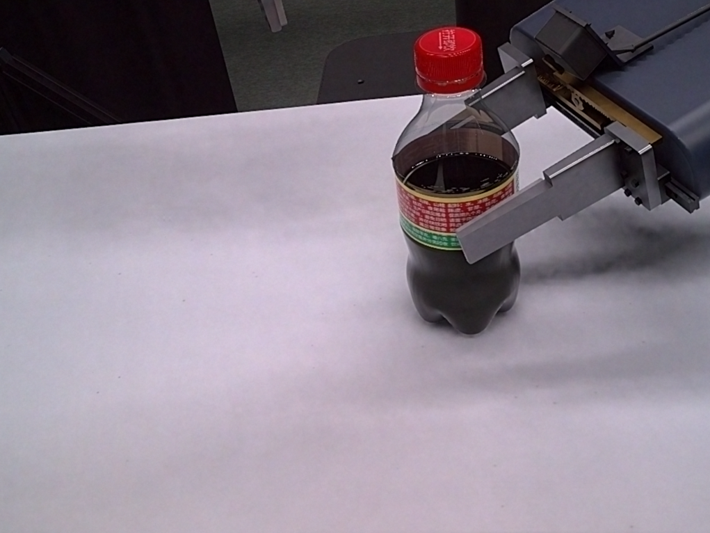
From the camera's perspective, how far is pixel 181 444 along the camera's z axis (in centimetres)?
41.4

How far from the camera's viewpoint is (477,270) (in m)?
0.41

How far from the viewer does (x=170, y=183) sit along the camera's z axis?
0.60 m

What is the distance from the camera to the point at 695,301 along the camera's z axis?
44.0cm

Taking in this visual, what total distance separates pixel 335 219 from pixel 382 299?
8.6 centimetres

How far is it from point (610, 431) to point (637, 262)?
0.12 m

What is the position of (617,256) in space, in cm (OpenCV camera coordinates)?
(15.3, -0.6, 47.5)

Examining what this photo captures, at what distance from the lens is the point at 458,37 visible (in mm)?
358

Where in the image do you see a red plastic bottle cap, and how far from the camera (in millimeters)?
(440, 52), 350 millimeters

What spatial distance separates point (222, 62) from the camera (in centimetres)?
178.0

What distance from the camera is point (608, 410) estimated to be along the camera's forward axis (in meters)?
0.39

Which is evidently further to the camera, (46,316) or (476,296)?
(46,316)

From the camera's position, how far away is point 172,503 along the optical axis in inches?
15.28

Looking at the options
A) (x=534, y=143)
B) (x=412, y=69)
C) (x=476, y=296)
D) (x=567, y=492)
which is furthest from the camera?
(x=412, y=69)

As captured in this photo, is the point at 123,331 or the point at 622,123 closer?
the point at 622,123

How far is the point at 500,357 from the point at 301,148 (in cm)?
25.5

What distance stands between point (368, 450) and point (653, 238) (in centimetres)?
21.9

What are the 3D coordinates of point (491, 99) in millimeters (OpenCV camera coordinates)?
(72, -89, 430)
